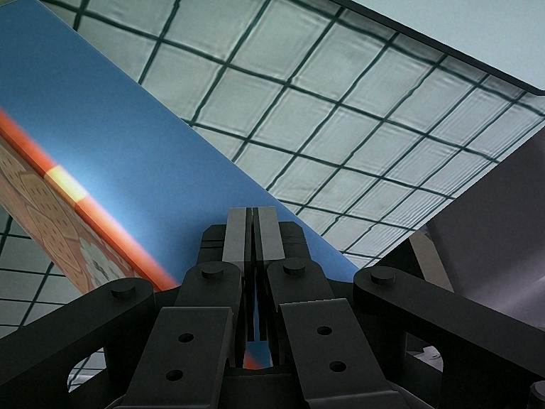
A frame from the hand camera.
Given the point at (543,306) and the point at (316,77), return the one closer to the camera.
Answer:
Looks like the point at (316,77).
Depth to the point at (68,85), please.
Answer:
That's 0.20 metres.
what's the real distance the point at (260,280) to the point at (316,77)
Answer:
Just about 0.20 metres.
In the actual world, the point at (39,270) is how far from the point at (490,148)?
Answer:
Around 0.35 metres.
